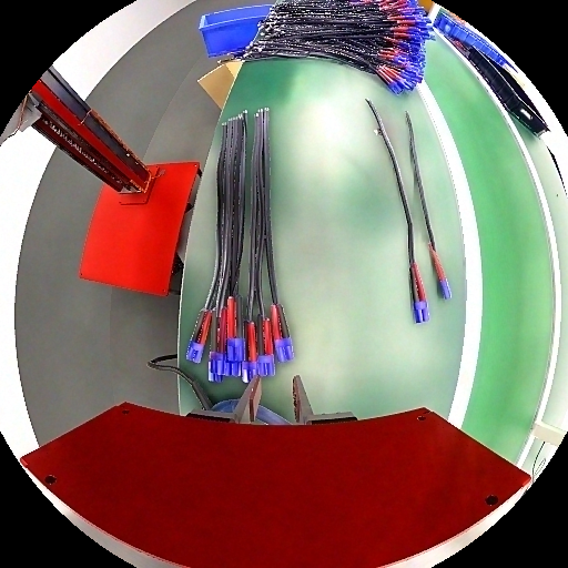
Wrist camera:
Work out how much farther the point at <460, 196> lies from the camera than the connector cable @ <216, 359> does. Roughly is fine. ~4 cm
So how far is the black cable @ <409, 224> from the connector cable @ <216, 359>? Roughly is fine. ~28 cm
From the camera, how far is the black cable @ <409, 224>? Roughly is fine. ~24 cm
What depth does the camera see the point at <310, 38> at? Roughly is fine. ~27 cm
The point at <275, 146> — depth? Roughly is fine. ~26 cm
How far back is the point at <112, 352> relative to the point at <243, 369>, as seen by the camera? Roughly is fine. ~73 cm
